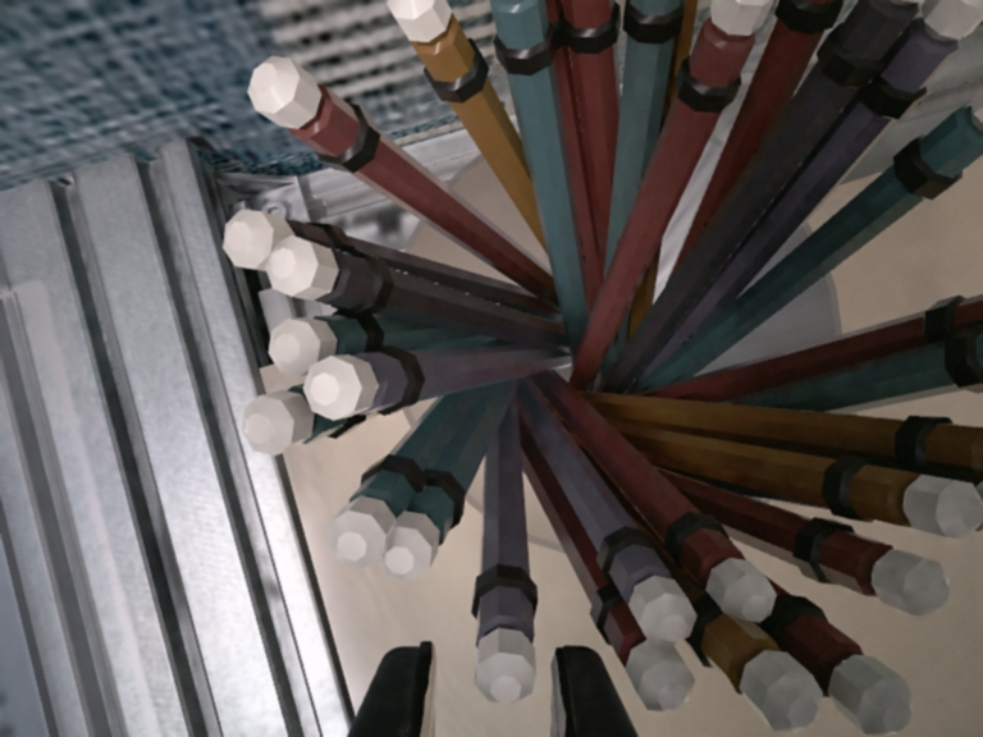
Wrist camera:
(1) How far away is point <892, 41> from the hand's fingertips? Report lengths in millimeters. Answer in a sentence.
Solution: Right now, point <892, 41> is 97 mm from the gripper tips.
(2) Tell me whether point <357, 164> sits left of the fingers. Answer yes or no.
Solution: yes
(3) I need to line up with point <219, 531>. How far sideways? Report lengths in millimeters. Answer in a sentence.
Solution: The side-to-side move that centers the gripper on point <219, 531> is 88 mm left.
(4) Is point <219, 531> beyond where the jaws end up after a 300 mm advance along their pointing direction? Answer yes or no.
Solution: no
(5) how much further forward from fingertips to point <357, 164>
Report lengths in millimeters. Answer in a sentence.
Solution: Moving straight along its axis, the tool tip reaches the level of point <357, 164> after 40 mm.
